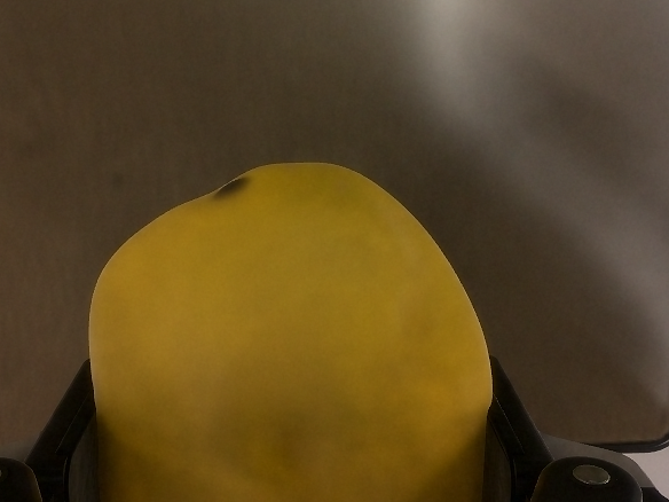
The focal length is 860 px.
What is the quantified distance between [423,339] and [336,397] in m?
0.015

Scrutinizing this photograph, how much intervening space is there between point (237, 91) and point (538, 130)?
0.077 m

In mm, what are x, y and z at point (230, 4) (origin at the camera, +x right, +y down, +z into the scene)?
(-26, -62, 216)

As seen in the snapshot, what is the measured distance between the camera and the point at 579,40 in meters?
0.203

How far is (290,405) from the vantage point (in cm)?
11.0

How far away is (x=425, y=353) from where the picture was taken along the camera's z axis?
116 mm

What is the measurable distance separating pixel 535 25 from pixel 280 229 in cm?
12.1

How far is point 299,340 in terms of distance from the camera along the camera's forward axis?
109 mm

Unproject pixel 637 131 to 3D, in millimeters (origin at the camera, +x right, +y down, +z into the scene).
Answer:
(70, -28, 203)

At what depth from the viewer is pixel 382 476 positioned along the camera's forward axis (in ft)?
0.366

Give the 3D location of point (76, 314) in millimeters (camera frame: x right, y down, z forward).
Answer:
(-66, 16, 218)

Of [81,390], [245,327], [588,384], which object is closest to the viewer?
[245,327]

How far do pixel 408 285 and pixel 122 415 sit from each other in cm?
4.3

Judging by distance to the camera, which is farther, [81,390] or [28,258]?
[28,258]

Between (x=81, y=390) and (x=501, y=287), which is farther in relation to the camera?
(x=501, y=287)

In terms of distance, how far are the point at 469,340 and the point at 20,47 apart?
0.467 ft

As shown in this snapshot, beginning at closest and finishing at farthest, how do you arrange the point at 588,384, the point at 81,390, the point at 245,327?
the point at 245,327 → the point at 81,390 → the point at 588,384

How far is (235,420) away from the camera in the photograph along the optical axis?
0.109 metres

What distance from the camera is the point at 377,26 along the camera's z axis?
0.218 m

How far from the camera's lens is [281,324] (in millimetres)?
109

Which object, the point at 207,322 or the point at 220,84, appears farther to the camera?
the point at 220,84

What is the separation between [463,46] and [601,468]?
134 mm

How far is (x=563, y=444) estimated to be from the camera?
0.122 m
